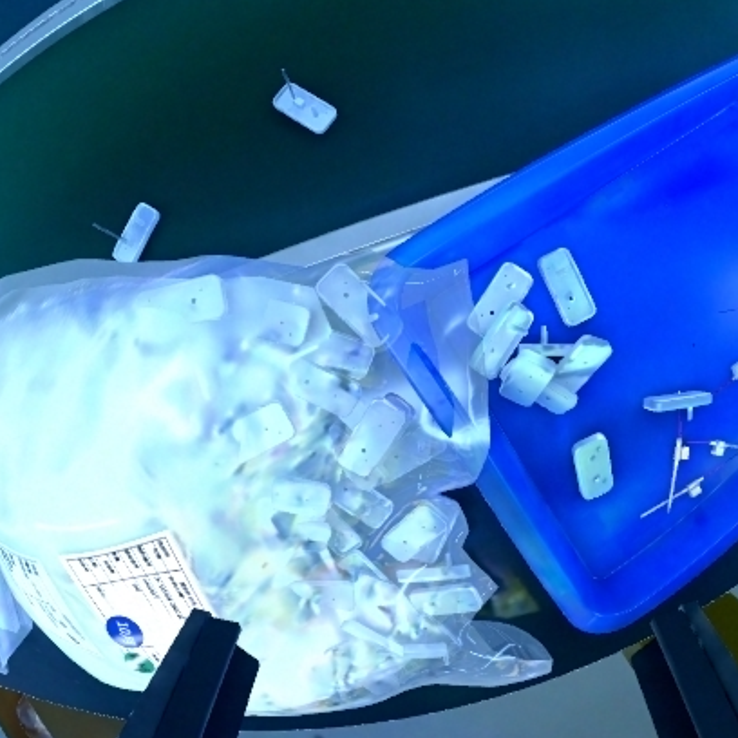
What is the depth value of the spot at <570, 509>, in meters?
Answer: ~0.237 m
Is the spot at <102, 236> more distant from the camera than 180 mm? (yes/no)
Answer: yes
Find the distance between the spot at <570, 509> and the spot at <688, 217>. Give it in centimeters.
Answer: ~19.5 cm
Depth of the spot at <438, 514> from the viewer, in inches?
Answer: ~9.0 in
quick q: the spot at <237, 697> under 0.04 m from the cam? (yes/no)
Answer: no
